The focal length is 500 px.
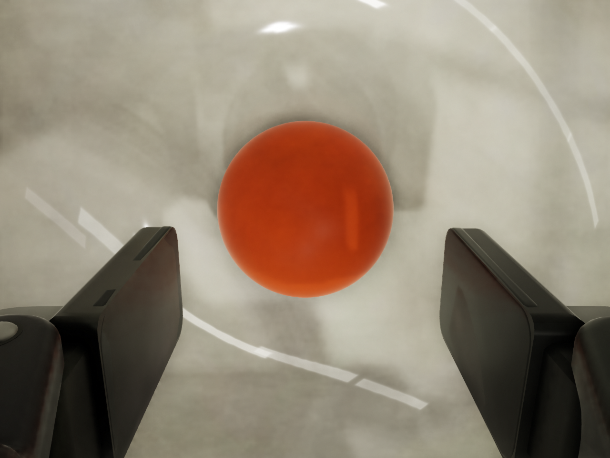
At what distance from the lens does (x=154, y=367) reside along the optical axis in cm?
8.0

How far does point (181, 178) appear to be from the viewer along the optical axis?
12.7 centimetres

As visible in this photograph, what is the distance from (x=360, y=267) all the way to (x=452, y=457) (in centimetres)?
6.0

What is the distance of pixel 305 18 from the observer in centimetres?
11.3

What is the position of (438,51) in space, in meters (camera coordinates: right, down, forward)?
(0.030, -0.040, 0.113)

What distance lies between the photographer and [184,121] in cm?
12.2

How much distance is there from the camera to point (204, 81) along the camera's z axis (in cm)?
11.9

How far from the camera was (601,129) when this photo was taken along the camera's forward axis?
106 mm

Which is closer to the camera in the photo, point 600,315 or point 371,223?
point 600,315

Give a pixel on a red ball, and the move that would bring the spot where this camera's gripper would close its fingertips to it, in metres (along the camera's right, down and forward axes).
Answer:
(336, 203), offset (0.005, -0.014, -0.003)

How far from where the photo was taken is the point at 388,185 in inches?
4.22

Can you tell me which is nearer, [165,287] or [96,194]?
[165,287]

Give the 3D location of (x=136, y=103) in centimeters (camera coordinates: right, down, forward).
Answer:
(-3.9, -2.9, 11.7)

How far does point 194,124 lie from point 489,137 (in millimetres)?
72

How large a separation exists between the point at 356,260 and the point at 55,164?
0.07m

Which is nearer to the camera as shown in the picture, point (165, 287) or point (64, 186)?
point (165, 287)

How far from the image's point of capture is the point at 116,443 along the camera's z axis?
64 mm

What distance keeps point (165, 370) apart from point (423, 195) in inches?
3.23
